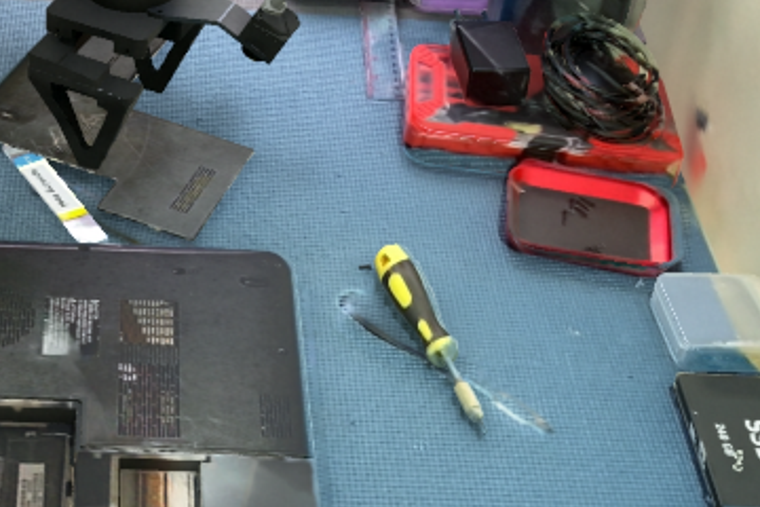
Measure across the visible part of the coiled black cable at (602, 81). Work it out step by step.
Real size ≈ 7.4 cm
Endpoints: (542, 81), (658, 81)
Size in the image = 658 − 542 = 116 px
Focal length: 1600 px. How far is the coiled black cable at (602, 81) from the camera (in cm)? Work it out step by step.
Depth = focal length × real size ÷ size in the image = 1600 × 7.4 ÷ 116 = 102.1 cm
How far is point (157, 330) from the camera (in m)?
0.853
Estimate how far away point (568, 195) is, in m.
1.027
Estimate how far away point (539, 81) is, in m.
1.090
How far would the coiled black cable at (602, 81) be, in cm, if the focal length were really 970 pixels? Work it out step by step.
Depth = focal length × real size ÷ size in the image = 970 × 7.4 ÷ 116 = 61.9 cm
